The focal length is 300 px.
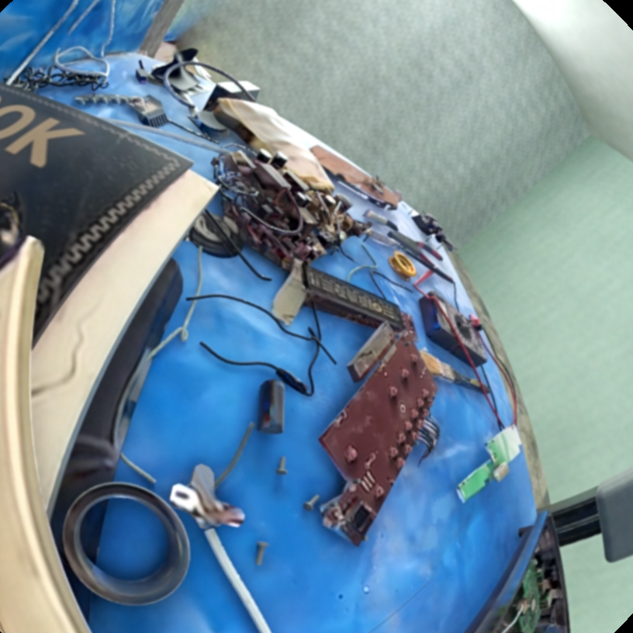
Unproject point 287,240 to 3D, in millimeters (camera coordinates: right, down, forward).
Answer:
(-23, -60, 231)

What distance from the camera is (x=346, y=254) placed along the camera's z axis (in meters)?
0.317

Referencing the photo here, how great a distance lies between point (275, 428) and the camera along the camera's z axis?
0.461ft

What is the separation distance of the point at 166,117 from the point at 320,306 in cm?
28.8

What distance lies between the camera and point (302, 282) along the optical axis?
0.224 metres

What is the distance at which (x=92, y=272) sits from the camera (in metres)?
0.091

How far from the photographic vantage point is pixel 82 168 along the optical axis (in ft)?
0.318

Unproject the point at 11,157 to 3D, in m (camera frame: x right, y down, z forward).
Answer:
(-0.138, -0.074, 0.072)

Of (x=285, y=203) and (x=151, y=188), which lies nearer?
(x=151, y=188)

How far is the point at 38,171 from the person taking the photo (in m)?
0.080

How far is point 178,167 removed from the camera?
13.9cm

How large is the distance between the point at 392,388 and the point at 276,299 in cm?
10.3

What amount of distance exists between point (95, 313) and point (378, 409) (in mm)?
168

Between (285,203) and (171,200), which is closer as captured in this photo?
(171,200)

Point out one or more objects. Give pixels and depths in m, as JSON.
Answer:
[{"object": "long green circuit board", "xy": [496, 465], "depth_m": 0.249}, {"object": "dark red circuit board", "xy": [397, 404], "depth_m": 0.203}, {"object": "dark ring", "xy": [114, 589], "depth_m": 0.055}]

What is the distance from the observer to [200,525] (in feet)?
0.300

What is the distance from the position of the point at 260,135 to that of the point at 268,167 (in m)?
0.098

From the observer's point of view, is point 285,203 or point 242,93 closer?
point 285,203
